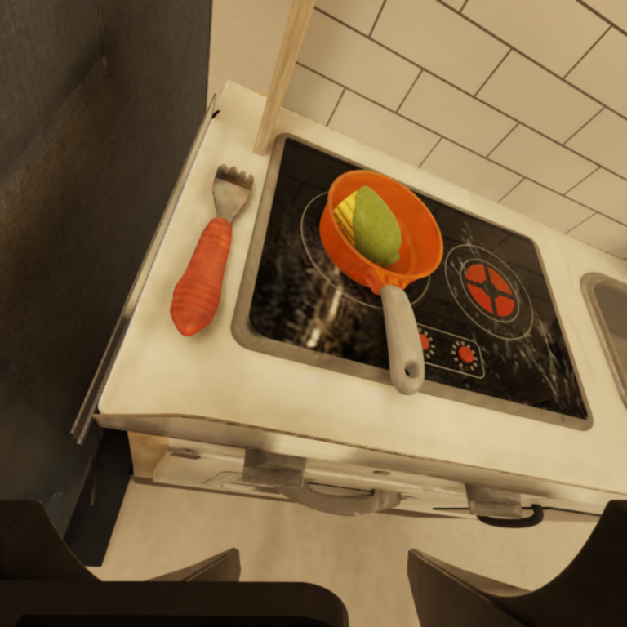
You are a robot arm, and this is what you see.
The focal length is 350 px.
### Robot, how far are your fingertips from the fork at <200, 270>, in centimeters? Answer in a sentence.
The fork at <200, 270> lies roughly 14.2 cm from the fingertips.

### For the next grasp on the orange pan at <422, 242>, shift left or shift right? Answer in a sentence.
In this image, the orange pan at <422, 242> sits on the gripper's right.

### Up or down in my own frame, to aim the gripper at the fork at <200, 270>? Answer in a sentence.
For pointing at the fork at <200, 270>, the required vertical shift in the tool frame is up.

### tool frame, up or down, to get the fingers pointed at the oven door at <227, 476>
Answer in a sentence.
In the gripper's own frame, pointing straight at the oven door at <227, 476> requires the gripper to move down.

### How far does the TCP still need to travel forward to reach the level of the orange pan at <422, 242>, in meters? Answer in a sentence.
The axial distance from the jaws to the orange pan at <422, 242> is 0.166 m.

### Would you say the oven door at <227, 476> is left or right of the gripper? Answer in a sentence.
With the gripper as reference, the oven door at <227, 476> sits to the left.

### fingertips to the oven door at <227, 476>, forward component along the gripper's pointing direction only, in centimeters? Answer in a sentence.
In the pointing direction, the distance still to close between the jaws and the oven door at <227, 476> is 17.7 cm.

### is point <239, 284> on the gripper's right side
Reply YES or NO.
NO.

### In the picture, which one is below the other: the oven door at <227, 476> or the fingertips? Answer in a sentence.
In the picture, the fingertips are below the oven door at <227, 476>.

